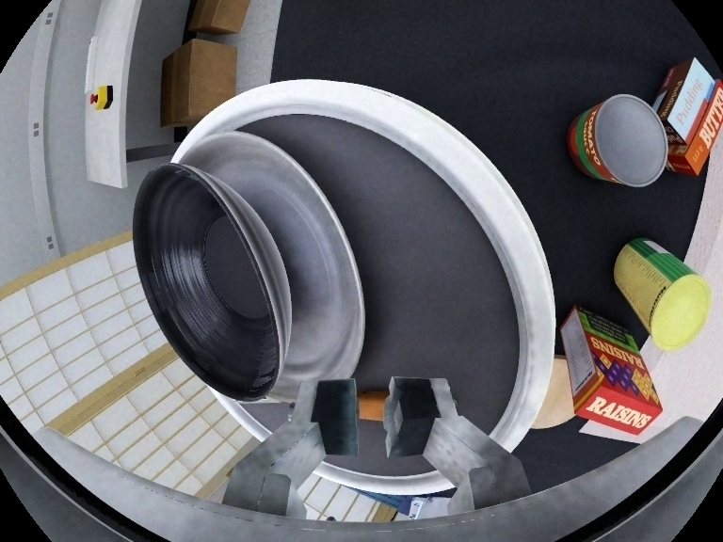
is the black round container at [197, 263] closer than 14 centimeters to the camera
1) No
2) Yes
1) No
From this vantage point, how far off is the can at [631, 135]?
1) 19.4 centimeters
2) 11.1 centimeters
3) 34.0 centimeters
2) 11.1 centimeters
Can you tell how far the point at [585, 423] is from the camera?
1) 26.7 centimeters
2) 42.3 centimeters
1) 26.7 centimeters
